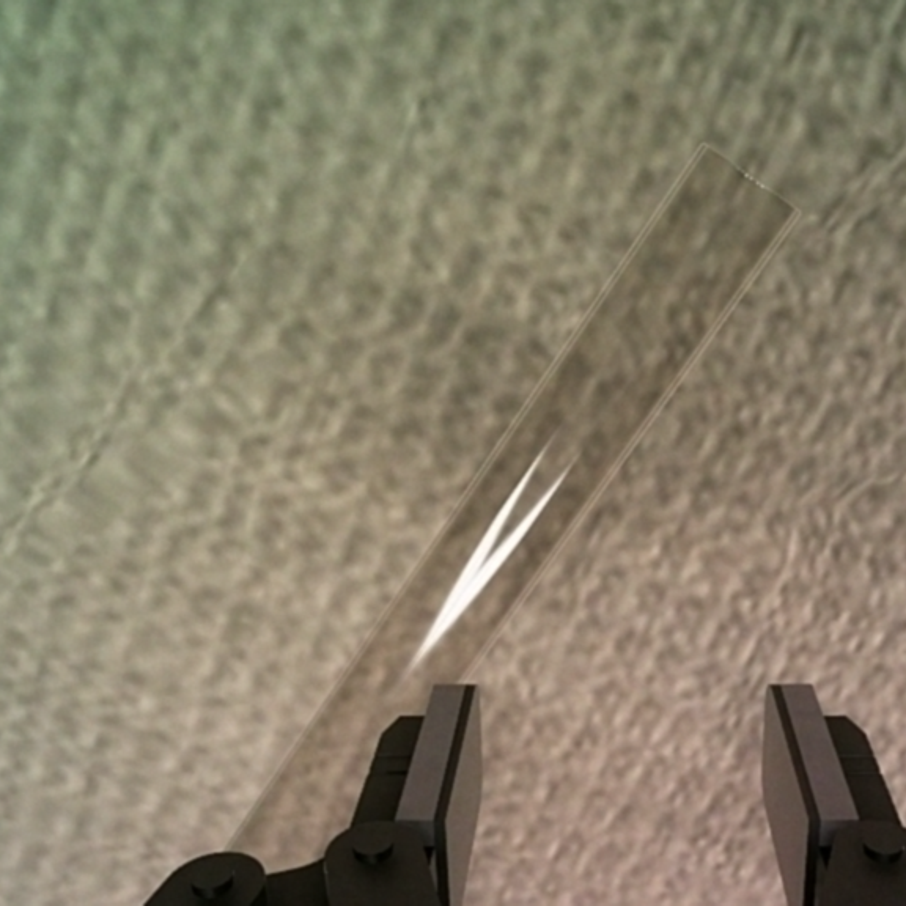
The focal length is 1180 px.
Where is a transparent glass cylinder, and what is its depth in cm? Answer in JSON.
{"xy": [493, 579], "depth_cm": 20.3}
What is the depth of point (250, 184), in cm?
20.2
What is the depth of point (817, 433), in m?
0.218
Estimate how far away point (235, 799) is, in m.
0.240
